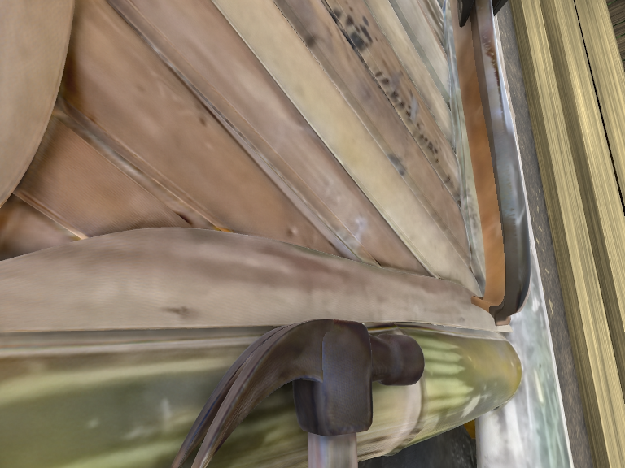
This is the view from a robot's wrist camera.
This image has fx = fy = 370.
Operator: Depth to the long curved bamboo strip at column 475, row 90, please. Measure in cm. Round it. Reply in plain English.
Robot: Relative to the camera, the long curved bamboo strip at column 475, row 90 sits at a depth of 27cm.
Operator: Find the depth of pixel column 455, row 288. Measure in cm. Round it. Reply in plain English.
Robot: By my estimate, pixel column 455, row 288 is 28cm from the camera.
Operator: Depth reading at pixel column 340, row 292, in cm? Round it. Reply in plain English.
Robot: Pixel column 340, row 292 appears at a camera distance of 19cm.
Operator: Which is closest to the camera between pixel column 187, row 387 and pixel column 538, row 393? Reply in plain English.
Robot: In this photo, of pixel column 187, row 387 and pixel column 538, row 393, the one closer to the camera is pixel column 187, row 387.
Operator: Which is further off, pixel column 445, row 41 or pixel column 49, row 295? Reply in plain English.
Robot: Of pixel column 445, row 41 and pixel column 49, row 295, the more remote from the camera is pixel column 445, row 41.
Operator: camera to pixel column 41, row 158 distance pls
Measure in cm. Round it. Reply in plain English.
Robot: Looking through the camera, pixel column 41, row 158 is about 13cm away.
